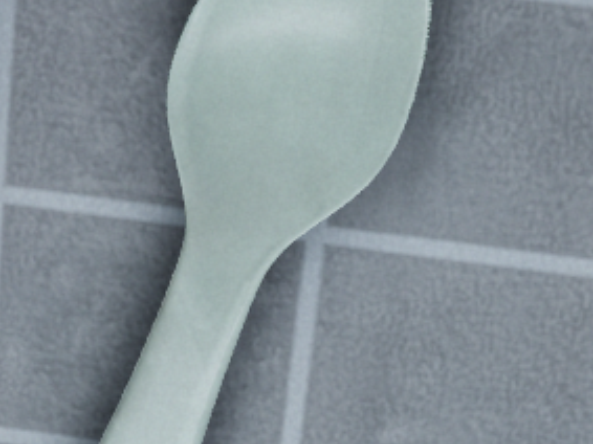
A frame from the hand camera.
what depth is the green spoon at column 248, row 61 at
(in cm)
approximately 22 cm
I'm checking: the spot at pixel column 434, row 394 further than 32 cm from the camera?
no
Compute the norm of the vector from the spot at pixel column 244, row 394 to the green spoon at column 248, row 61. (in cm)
approximately 5 cm
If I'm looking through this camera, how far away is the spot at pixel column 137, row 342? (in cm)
approximately 23 cm
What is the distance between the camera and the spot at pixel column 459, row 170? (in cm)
approximately 22 cm
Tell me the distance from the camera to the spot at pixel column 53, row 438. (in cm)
approximately 24 cm
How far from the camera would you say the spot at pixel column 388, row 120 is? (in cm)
approximately 21 cm
